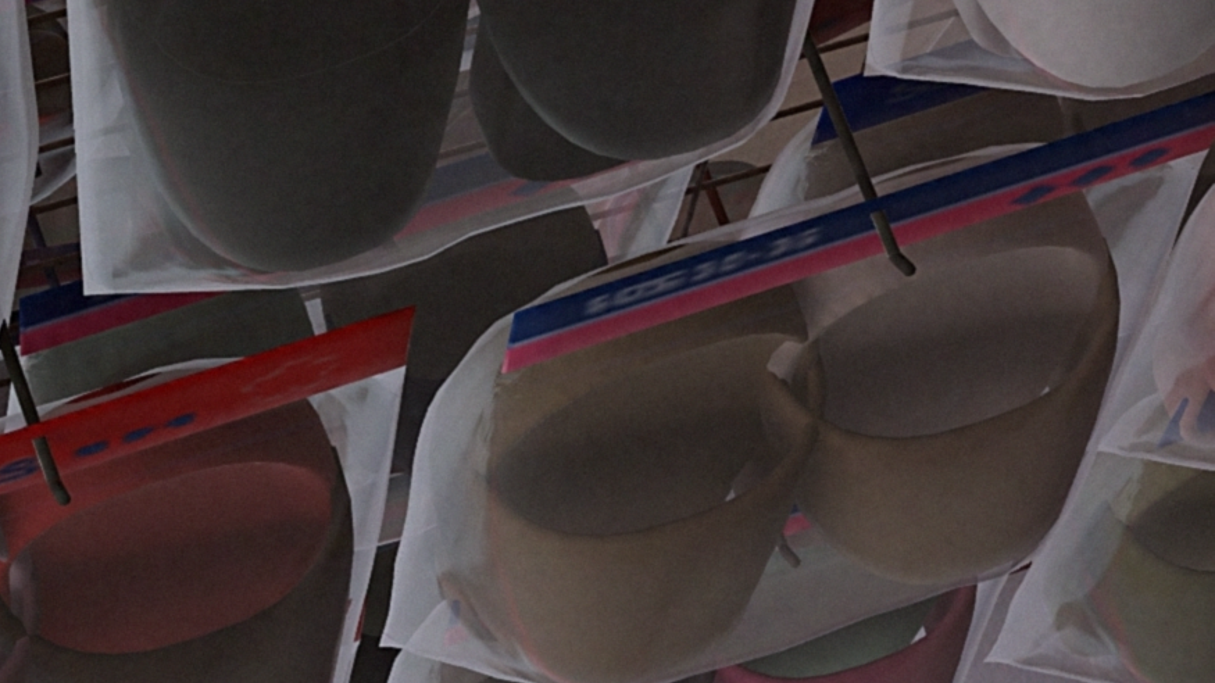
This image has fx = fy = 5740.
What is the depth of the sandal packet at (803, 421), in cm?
174.8
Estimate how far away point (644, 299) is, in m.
1.619
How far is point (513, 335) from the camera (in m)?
1.608
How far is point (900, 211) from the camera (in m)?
1.626
